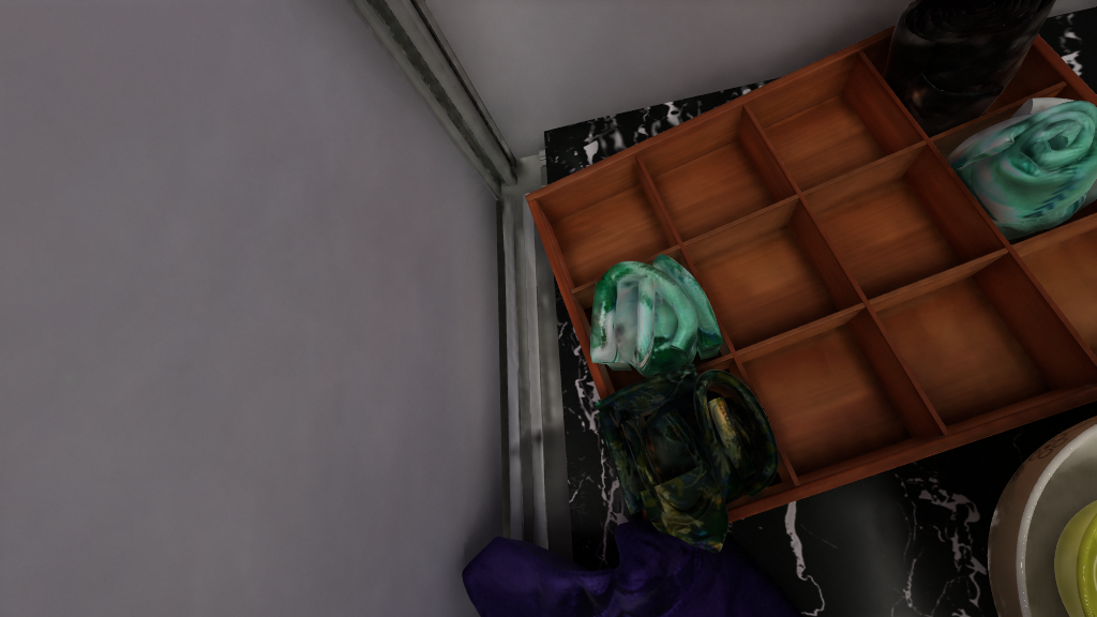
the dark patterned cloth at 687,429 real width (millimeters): 94
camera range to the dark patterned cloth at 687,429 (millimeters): 295
